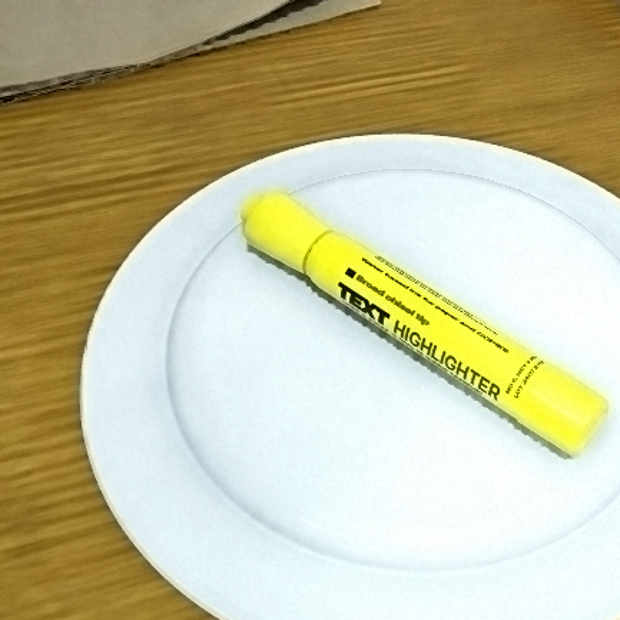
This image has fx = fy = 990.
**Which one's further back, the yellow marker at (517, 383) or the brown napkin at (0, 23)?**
The brown napkin.

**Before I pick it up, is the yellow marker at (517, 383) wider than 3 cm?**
No.

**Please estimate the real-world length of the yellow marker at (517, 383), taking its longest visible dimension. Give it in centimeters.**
9.3 cm.

